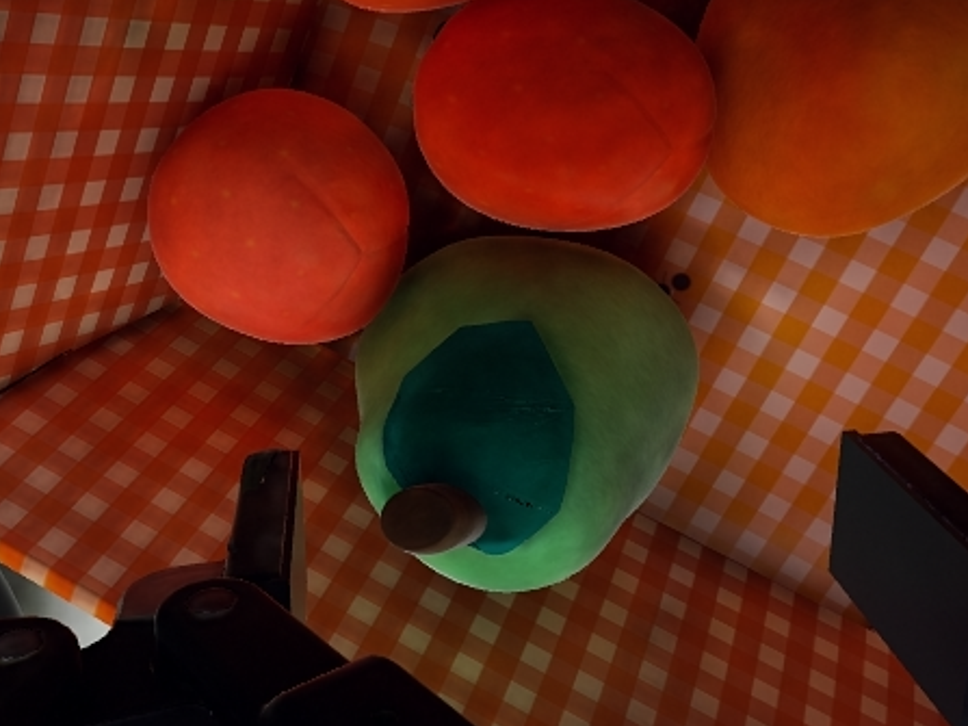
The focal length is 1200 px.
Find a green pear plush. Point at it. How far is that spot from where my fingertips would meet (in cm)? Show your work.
Where the fingertips would meet: pixel (553, 477), depth ≈ 17.3 cm
Green pear plush: pixel (507, 356), depth ≈ 19.8 cm
Ahead = object depth − fingertip depth = 19.8 − 17.3 = 2.5 cm
Right of the fingertips ≈ -0.3 cm
Down from the fingertips ≈ -1.8 cm
Straight-line distance = √(ahead² + right² + down²) = √(2.5² + (-0.3)² + (-1.8)²) = 3.1 cm
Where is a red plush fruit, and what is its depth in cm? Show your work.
Location: (516, 109)
Opposite edges: (415, 78), (712, 137)
Size in pixels = √((712 − 415)² + (137 − 78)²) = 303 px
Actual size ≈ 5.1 cm
Distance from the camera = focal length × actual size ÷ size in pixels = 1200 × 5.1 ÷ 303 = 20.2 cm
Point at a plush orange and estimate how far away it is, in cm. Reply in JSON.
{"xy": [880, 44], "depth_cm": 17.7}
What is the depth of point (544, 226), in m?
0.214
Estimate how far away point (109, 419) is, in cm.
24.0
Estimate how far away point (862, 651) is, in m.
0.248
